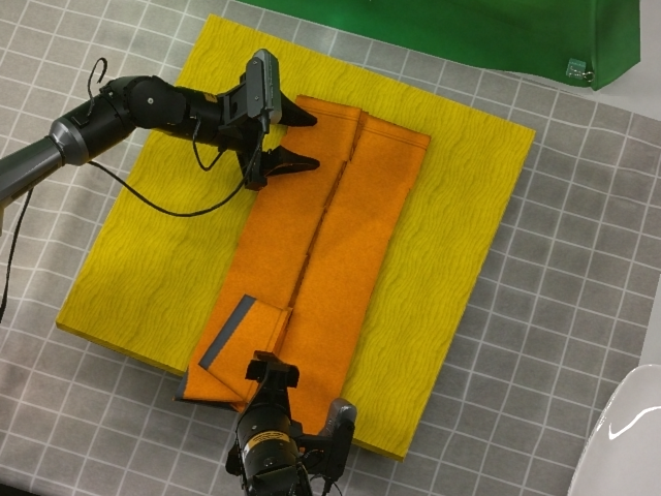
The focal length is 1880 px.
- depth reading for the board @ x=458, y=173: 2.18 meters
- depth reading for point x=82, y=368: 2.16 meters
- distance from camera to point x=632, y=3: 2.19 meters
- viewer distance to point x=91, y=280: 2.12 meters
- distance from camera to point x=544, y=230: 2.25 meters
- point x=411, y=274 depth estimate: 2.13 meters
- depth of point x=149, y=281: 2.12 meters
